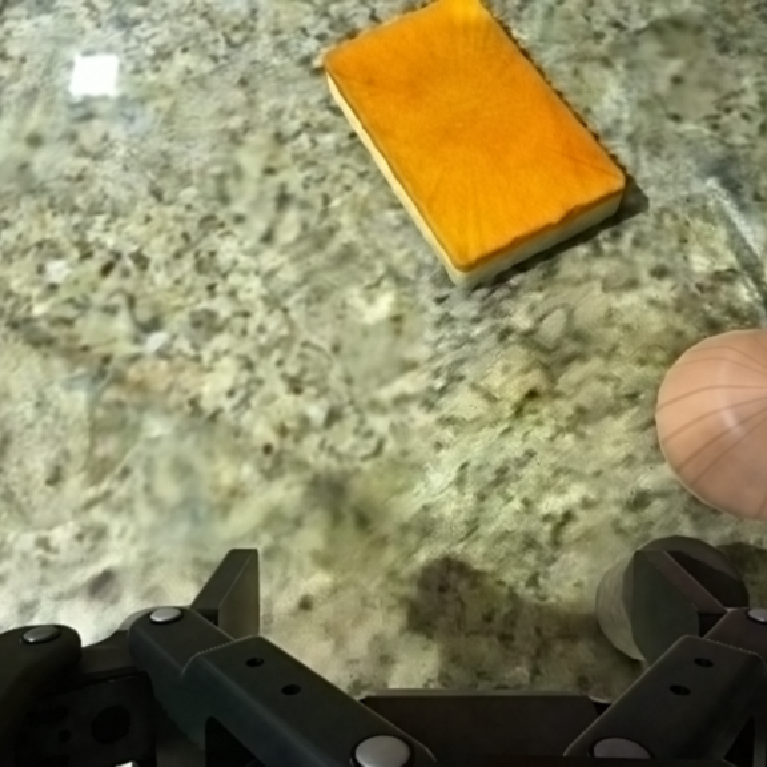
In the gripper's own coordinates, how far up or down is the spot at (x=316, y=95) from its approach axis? Move 15.6 centimeters up.
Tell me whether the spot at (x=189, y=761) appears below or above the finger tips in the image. In the image, the spot at (x=189, y=761) is below the finger tips.
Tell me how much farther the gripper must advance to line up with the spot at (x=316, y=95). It's 13.6 centimeters.
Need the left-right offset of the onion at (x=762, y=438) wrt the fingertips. My estimate is 8.2 centimeters to the right.
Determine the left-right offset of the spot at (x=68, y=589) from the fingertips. That's 11.8 centimeters to the left.
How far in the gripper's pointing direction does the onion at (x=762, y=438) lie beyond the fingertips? The onion at (x=762, y=438): 0.7 centimeters.
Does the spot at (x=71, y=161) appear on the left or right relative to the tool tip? My answer: left.
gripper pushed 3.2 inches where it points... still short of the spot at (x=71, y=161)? Yes
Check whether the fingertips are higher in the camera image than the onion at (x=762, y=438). No.
